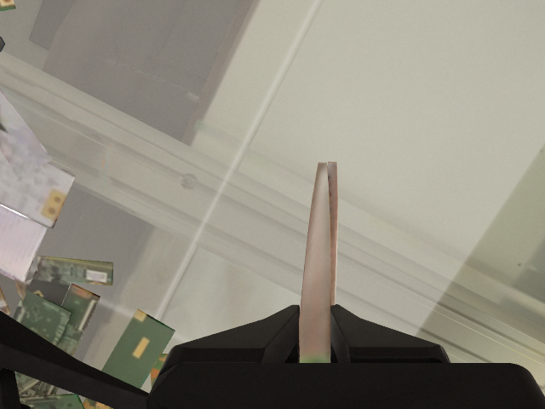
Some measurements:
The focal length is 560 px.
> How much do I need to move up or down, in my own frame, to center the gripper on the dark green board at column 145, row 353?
down 16.4 centimeters
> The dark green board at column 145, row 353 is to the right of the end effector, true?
no
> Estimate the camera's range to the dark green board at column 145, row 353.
about 46.2 centimeters
